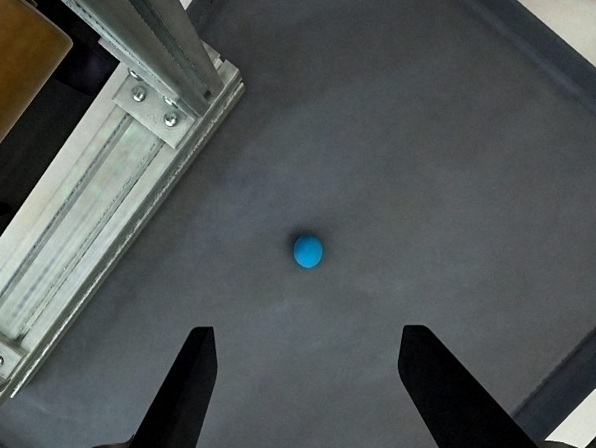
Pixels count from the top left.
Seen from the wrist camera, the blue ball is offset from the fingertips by 0.025 m right.
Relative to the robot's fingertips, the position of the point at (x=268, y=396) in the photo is lower.
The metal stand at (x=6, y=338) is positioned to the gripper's left.
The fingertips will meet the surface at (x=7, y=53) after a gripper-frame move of 0.120 m left, 0.105 m up and 0.030 m forward.
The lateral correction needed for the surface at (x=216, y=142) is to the left.
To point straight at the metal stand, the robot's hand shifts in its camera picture down.
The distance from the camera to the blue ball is 0.210 m.
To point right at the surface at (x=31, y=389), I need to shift 0.338 m left and 0.225 m down.
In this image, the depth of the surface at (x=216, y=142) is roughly 0.235 m.
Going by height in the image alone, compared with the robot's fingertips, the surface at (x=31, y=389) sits lower.
